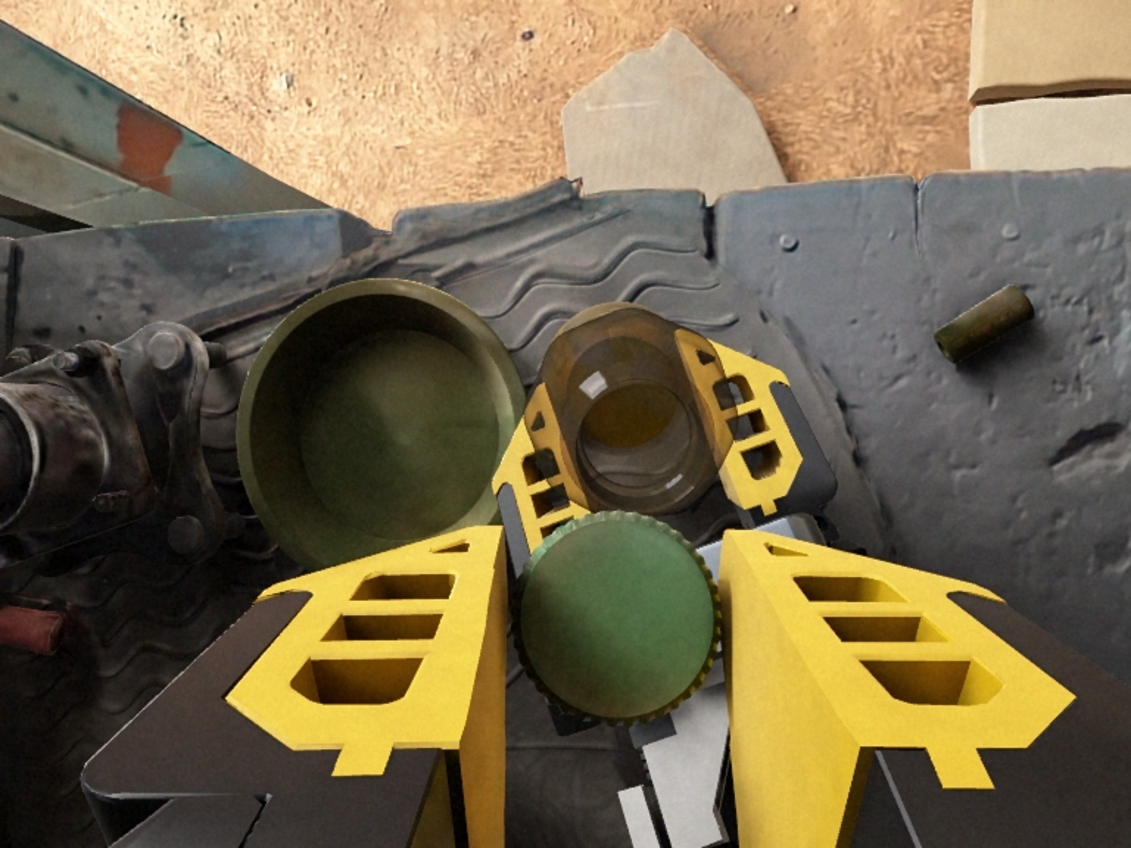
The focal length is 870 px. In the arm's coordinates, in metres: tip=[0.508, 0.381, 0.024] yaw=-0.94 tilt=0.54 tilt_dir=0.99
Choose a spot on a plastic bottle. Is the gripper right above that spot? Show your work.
Plastic bottle: at (620, 384)
Where the gripper would land: (662, 512)
Gap right in the image ≈ -0.004 m
Gap up in the image ≈ 0.028 m
Image right, in the arm's axes = (cos(yaw), sin(yaw)) = (cos(-0.94), sin(-0.94)) = (0.590, -0.808)
Image up, in the arm's axes = (-sin(yaw), cos(yaw)) = (0.808, 0.590)
Move = gap right × image right + gap up × image up = -0.004 × (0.590, -0.808) + 0.028 × (0.808, 0.590) = (0.020, 0.020) m
Goal = tip + move = (0.508, 0.381) + (0.020, 0.020) = (0.528, 0.401) m
Length of the move = √(0.020² + 0.020²) = 0.028 m
Lined up (within 0.02 m)? 0.028 ≥ 0.02, so no
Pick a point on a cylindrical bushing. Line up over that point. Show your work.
Cylindrical bushing: at (1009, 306)
Where the gripper would land: (662, 512)
Gap right in the image ≈ 0.116 m
Gap up in the image ≈ 0.064 m
Image right, in the arm's axes = (cos(yaw), sin(yaw)) = (cos(-0.94), sin(-0.94)) = (0.590, -0.808)
Image up, in the arm's axes = (-sin(yaw), cos(yaw)) = (0.808, 0.590)
Move = gap right × image right + gap up × image up = 0.116 × (0.590, -0.808) + 0.064 × (0.808, 0.590) = (0.120, -0.056) m
Goal = tip + move = (0.508, 0.381) + (0.120, -0.056) = (0.628, 0.325) m
Length of the move = √(0.120² + (-0.056)²) = 0.132 m
Already lined up (within 0.02 m)? 0.132 ≥ 0.02, so no
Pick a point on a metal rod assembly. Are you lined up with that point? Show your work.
Metal rod assembly: at (78, 490)
Where the gripper would land: (662, 512)
Gap right in the image ≈ -0.241 m
Gap up in the image ≈ -0.007 m (measured in the arm's xy plane; from this camera angle, the point appears above the landing spot)
Image right, in the arm's axes = (cos(yaw), sin(yaw)) = (cos(-0.94), sin(-0.94)) = (0.590, -0.808)
Image up, in the arm's axes = (-sin(yaw), cos(yaw)) = (0.808, 0.590)
Move = gap right × image right + gap up × image up = -0.241 × (0.590, -0.808) + (-0.007) × (0.808, 0.590) = (-0.148, 0.191) m
Goal = tip + move = (0.508, 0.381) + (-0.148, 0.191) = (0.360, 0.572) m
Length of the move = √((-0.148)² + 0.191²) = 0.242 m
Lined up (within 0.02 m)? 0.242 ≥ 0.02, so no
